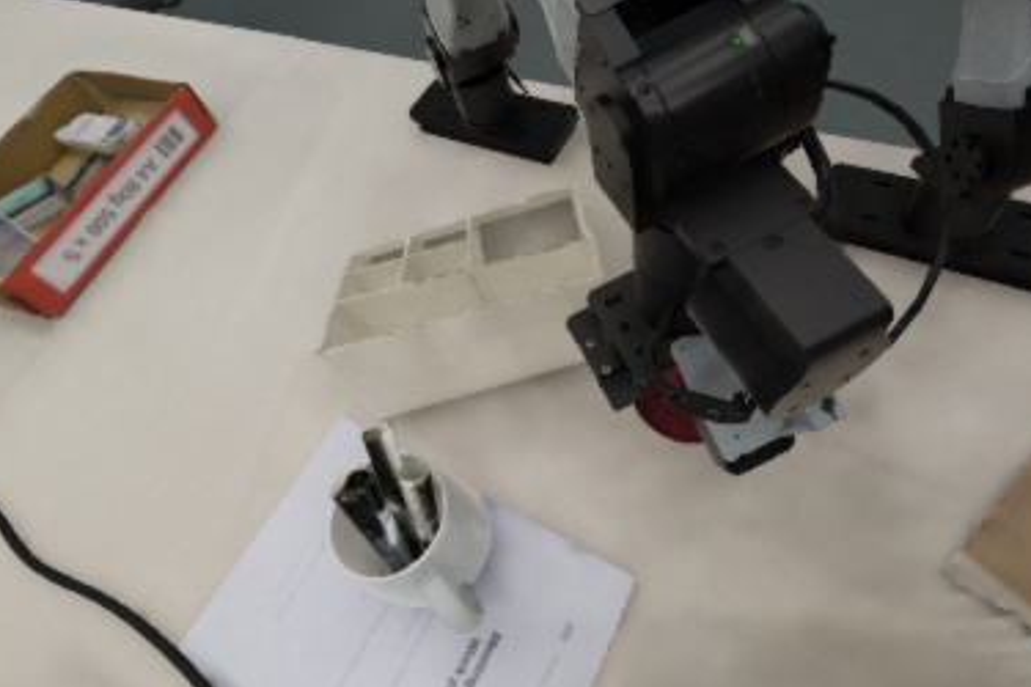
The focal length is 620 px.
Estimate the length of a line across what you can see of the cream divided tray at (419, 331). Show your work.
True size ≈ 24.1 cm
Edges: (316, 355), (601, 265)
Size in the image = √((601 − 316)² + (355 − 265)²) = 299 px
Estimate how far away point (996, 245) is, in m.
0.491
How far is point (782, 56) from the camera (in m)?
0.206
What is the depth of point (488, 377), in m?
0.529
